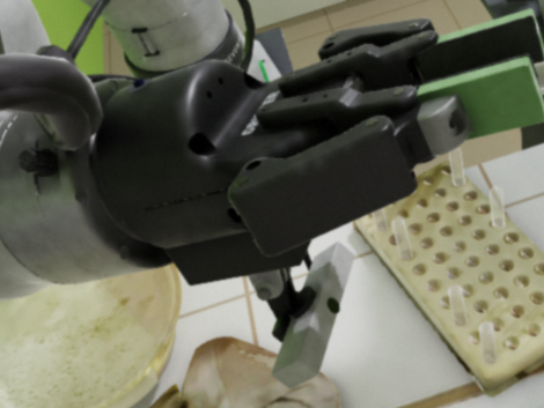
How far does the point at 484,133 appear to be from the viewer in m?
0.246

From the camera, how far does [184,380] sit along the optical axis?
659mm

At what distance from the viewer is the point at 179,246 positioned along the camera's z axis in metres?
0.327

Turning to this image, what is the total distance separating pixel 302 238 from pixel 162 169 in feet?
0.234

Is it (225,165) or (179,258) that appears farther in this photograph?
(179,258)

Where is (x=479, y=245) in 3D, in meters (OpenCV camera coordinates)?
(0.188, 0.038, 0.640)

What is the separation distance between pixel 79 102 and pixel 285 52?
689 mm

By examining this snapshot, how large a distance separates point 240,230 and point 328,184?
0.252 ft

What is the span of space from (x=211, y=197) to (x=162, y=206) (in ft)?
0.076

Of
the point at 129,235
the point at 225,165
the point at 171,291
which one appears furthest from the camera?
the point at 171,291

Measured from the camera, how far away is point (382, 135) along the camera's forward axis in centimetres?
23.0

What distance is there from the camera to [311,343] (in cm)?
33.7

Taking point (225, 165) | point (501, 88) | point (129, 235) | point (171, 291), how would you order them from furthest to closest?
point (171, 291)
point (129, 235)
point (225, 165)
point (501, 88)

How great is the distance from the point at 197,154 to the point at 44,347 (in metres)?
0.455

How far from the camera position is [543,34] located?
822mm

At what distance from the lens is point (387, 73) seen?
11.24 inches

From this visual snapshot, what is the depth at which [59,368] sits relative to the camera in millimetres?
667

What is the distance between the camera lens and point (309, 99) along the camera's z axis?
26.8 centimetres

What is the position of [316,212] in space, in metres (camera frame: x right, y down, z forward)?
(0.015, 0.003, 0.242)

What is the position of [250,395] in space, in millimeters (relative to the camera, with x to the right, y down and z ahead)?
(-16, 158, 612)

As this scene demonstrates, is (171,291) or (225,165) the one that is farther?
(171,291)

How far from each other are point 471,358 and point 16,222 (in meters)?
0.389
